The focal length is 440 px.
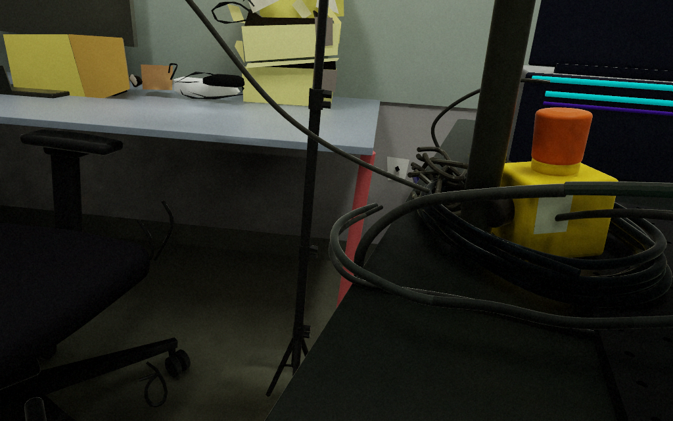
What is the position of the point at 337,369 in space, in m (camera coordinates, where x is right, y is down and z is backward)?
(0.001, 0.085, -0.236)

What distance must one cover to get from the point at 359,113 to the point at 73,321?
958 mm

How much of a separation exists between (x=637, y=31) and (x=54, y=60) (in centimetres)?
149.3

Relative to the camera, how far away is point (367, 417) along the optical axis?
0.679 ft

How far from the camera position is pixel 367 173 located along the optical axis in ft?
3.345

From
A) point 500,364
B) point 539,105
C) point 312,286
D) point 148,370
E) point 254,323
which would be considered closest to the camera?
point 500,364

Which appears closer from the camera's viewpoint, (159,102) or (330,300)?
(159,102)

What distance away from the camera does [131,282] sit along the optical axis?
3.154 feet

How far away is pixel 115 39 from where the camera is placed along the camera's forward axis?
130.3 centimetres

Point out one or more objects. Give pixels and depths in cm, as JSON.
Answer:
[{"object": "office chair", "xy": [101, 270], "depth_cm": 91.4}, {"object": "thick black cable", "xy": [359, 259], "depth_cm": 38.5}]

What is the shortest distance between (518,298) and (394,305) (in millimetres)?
92

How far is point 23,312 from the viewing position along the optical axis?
2.514ft

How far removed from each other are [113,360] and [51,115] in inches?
25.04

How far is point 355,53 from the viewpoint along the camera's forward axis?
168.5 centimetres

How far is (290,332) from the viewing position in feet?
4.965

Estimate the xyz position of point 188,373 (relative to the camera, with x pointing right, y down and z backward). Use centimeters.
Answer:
(-44.0, 48.3, -130.7)

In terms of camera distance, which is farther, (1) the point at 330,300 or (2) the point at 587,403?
(1) the point at 330,300

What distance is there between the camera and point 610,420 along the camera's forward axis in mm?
214
